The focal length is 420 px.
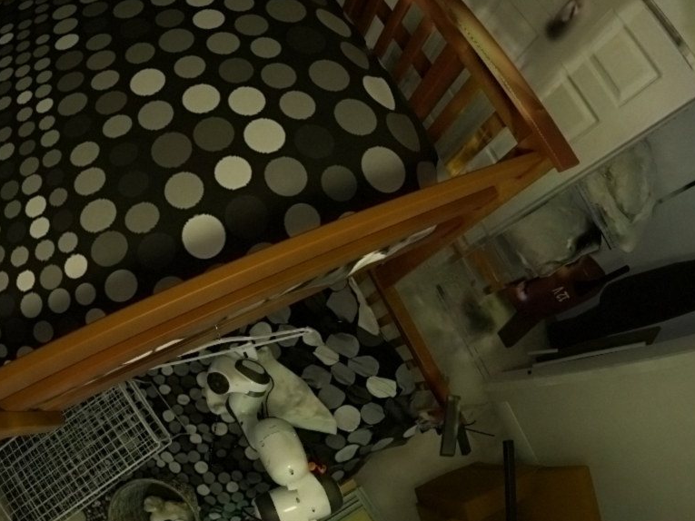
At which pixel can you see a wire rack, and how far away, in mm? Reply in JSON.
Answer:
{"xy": [85, 497], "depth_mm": 833}

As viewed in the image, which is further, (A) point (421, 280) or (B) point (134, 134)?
(A) point (421, 280)

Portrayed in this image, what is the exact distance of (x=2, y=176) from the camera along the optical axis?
54.1 centimetres

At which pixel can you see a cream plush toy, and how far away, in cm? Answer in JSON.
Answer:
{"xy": [175, 512], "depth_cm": 106.2}

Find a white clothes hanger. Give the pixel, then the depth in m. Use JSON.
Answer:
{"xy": [247, 339], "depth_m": 0.863}

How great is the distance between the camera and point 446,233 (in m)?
1.042

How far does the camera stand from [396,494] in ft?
6.929

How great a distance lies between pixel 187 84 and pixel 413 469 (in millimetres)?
2244

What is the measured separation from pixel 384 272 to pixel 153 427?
96.7 cm

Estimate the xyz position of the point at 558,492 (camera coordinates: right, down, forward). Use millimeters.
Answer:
(976, 1102, 1582)

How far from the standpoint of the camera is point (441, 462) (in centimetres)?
224.3

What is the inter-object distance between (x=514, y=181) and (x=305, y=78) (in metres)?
0.463

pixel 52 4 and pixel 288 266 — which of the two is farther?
pixel 52 4

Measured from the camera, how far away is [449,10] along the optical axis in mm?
722

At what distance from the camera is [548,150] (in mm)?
664

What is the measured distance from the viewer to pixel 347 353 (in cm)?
148.5

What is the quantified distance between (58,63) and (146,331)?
57.7cm

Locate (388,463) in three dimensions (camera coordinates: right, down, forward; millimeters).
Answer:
(215, 1147, 2164)

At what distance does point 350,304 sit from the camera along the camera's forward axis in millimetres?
1516

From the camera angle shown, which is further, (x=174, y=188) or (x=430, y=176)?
(x=430, y=176)
